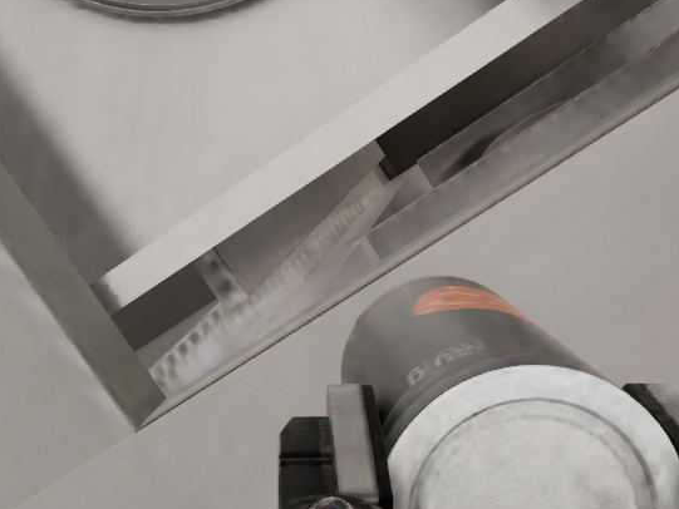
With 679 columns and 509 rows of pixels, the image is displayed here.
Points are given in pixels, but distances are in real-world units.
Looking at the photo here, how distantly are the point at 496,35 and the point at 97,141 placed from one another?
25.3 centimetres

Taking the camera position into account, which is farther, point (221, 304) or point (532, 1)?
point (221, 304)

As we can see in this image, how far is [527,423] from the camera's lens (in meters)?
0.138

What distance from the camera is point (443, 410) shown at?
5.39 inches

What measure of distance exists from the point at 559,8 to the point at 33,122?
0.304 meters

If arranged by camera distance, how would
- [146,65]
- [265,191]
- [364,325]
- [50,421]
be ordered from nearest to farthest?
[364,325] → [50,421] → [265,191] → [146,65]

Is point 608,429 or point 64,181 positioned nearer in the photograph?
point 608,429

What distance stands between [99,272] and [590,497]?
0.493m

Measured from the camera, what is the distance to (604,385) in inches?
5.41

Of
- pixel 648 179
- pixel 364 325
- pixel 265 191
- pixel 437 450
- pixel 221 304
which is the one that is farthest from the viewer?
pixel 221 304

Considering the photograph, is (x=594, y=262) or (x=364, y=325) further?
(x=594, y=262)

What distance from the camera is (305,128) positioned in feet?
1.852

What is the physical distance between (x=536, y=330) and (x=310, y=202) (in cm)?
68.3

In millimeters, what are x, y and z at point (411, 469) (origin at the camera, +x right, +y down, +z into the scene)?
(9, 27, 138)

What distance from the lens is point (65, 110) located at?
0.586 metres

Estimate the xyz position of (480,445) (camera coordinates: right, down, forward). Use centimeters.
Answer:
(1.8, 2.4, 13.8)

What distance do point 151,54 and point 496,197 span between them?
26.0cm

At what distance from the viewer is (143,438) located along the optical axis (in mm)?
409

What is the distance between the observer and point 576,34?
1.227m

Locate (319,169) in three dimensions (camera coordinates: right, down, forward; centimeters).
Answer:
(-0.8, -3.4, 44.6)

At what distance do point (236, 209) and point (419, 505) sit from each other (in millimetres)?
325

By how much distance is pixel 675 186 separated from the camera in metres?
0.353

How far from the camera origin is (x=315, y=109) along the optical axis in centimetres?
56.1
